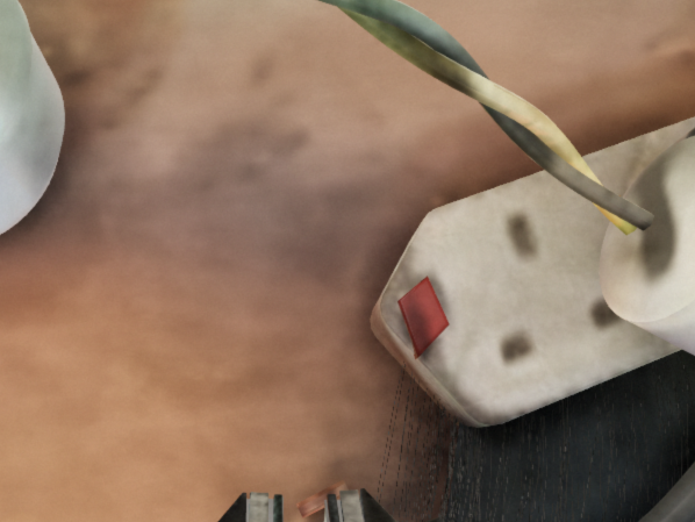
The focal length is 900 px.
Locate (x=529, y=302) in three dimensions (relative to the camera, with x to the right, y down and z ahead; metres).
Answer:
(0.040, 0.009, 0.203)

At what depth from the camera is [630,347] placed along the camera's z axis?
0.203 meters

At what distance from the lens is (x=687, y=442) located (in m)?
0.213

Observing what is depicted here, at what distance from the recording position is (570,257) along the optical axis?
206 mm

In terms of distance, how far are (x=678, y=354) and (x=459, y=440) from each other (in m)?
0.057

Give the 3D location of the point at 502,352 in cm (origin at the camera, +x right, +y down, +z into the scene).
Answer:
(3.3, 2.0, 20.0)

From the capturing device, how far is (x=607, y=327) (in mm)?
203

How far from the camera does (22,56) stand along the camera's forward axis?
0.176m

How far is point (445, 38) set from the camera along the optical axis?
109 millimetres

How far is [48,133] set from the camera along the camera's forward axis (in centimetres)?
19.5

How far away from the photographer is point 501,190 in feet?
0.684

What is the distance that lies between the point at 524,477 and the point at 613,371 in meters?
0.031

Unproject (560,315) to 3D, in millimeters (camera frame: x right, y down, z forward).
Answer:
(46, 12, 203)

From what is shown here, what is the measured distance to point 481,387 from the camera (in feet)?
0.650
